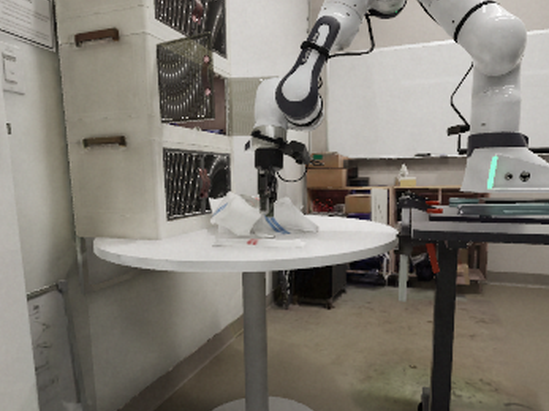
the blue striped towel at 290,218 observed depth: 44.0 inches
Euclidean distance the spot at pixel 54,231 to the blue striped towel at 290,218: 26.4 inches
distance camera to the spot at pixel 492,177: 34.7 inches
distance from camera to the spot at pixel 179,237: 43.6 inches
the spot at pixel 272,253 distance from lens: 33.9 inches
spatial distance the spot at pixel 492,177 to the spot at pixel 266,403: 39.2 inches
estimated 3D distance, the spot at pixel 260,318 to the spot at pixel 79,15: 39.4 inches
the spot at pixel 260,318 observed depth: 48.9 inches
